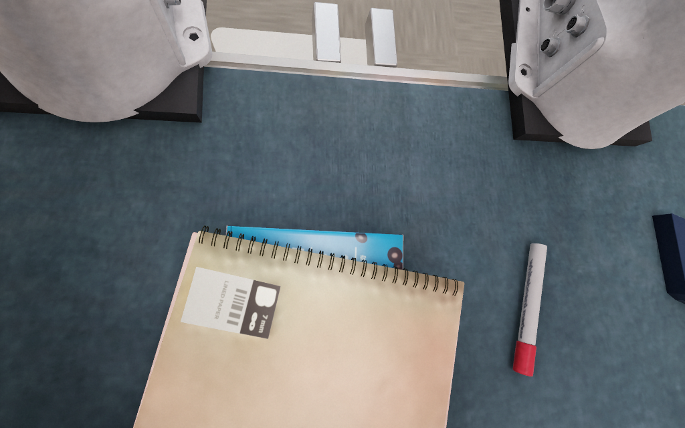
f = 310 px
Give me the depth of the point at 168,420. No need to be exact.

20 centimeters

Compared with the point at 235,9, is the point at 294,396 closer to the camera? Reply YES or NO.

YES

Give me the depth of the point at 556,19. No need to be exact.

33 centimeters

